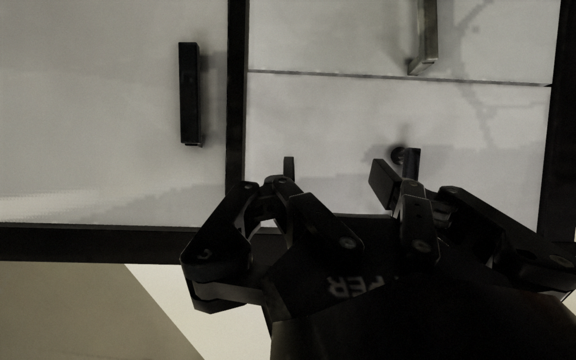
camera distance: the point at (393, 200) less than the point at (329, 276)? True or false?
Answer:
false
camera distance: the point at (421, 267) less than the point at (467, 43)? True or false?
Answer:
true
camera distance: the point at (301, 93) less than the point at (258, 299)? True or false?
Answer:
false
how far between the point at (258, 299) and the point at (329, 276)
Answer in meters.
Answer:
0.027 meters
How far off is the point at (88, 84) from whoever took this picture? Answer in meters.
Answer:
0.220 meters
How far apart, point to point, are the point at (467, 43) and the point at (393, 200)? Answer in meters.
Answer:
0.222 meters
